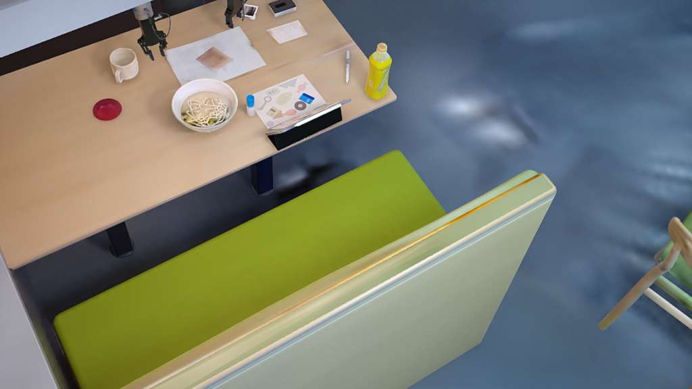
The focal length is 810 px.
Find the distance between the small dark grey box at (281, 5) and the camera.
Approximately 9.6 ft.

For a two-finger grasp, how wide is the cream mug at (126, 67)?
It measures about 0.3 ft.

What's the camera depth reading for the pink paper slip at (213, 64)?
Approximately 9.1 ft.

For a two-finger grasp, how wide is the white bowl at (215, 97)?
Probably around 0.7 ft.

